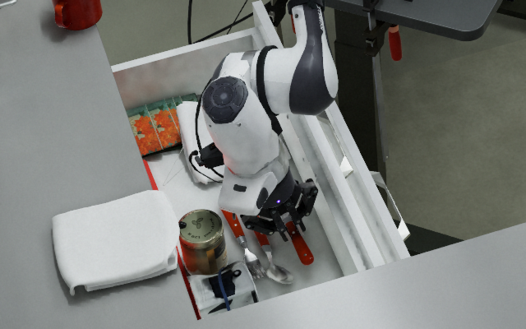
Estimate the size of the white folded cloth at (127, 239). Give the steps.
Real size ≈ 18.4 cm
Edge pixels: (56, 259), (179, 226)
Size in pixels = √((179 − 56)² + (259 − 226)²) = 127 px
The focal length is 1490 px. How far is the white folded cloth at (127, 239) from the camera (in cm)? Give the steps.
Depth = focal length × real size ÷ size in pixels = 1490 × 18.4 ÷ 127 = 215.9 cm
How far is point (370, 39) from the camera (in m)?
2.686
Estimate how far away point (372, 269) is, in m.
2.118
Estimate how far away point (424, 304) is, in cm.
206.7
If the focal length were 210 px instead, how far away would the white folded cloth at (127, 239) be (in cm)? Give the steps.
Depth = focal length × real size ÷ size in pixels = 210 × 18.4 ÷ 127 = 30.4 cm
